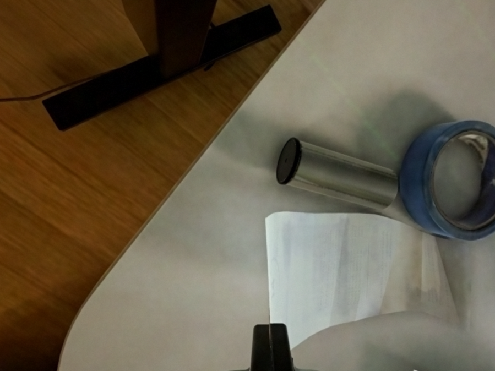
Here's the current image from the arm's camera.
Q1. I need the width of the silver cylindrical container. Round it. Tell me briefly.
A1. The silver cylindrical container is approximately 3 centimetres in width.

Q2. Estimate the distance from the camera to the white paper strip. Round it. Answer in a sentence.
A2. Relative to the camera, the white paper strip sits at a depth of 23 centimetres.

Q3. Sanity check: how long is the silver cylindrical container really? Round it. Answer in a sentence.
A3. Physically, the silver cylindrical container is about 9 centimetres in length.

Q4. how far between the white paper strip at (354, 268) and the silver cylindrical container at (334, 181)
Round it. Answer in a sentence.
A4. In the real scene, the white paper strip at (354, 268) and the silver cylindrical container at (334, 181) are separated by 7 centimetres, point to point.

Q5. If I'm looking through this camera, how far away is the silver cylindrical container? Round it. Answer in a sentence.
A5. The distance between the lens and the silver cylindrical container is 22 centimetres.

